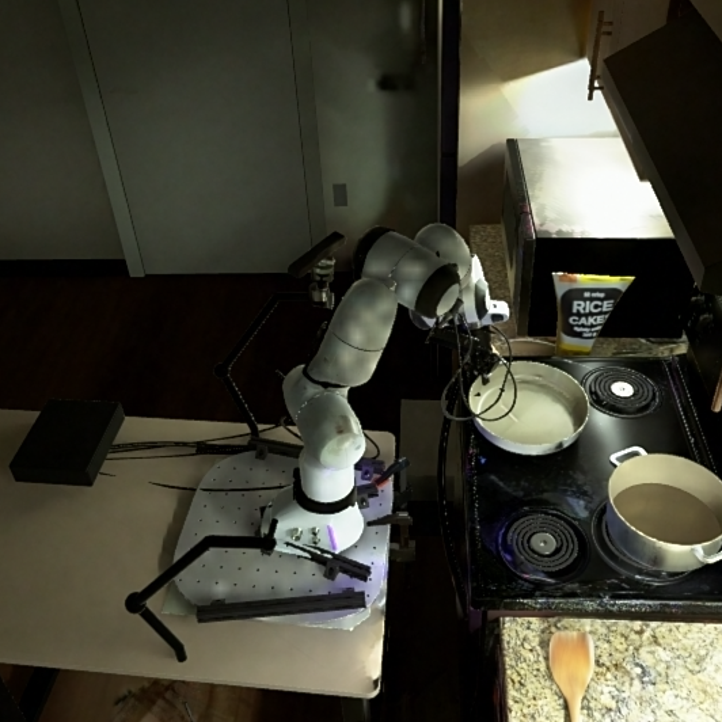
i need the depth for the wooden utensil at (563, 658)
about 5.5 ft
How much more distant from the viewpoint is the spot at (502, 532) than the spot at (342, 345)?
about 1.1 ft
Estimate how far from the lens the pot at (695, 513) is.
about 6.0 ft
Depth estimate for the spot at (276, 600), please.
about 5.7 ft
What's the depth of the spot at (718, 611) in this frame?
about 5.6 ft
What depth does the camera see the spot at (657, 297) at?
about 7.6 ft
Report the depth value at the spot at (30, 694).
about 8.2 ft
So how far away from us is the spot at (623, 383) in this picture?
about 7.2 ft
